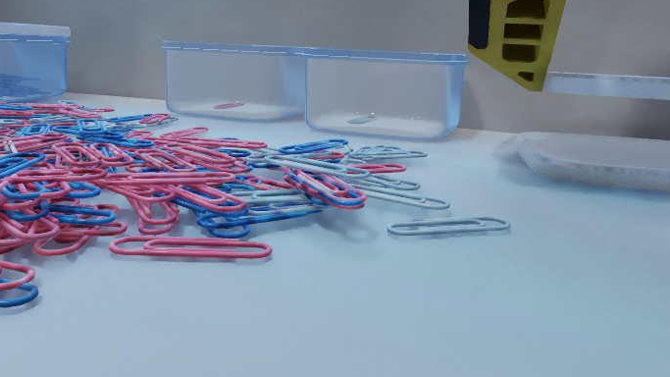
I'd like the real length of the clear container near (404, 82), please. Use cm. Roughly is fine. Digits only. 8
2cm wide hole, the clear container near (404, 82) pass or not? no
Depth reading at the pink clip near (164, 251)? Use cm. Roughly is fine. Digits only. 11
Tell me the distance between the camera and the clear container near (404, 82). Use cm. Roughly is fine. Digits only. 25
